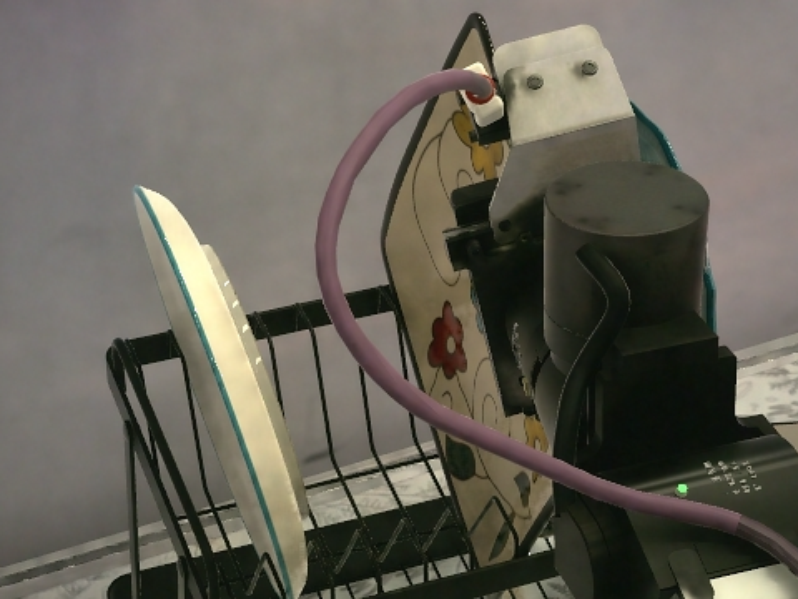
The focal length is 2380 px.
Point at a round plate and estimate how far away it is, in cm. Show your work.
Position in the image: (206, 290)
Edge pixels: (163, 196), (304, 584)
Size in the image = √((304 - 163)² + (584 - 196)²) = 413 px
True size ≈ 18.3 cm
Depth = focal length · true size / size in the image = 2380 · 18.3 / 413 = 105.5 cm
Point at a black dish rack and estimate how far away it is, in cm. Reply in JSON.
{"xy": [428, 523], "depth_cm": 137.7}
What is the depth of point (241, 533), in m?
1.437
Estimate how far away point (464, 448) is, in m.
1.177
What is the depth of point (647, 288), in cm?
81.1
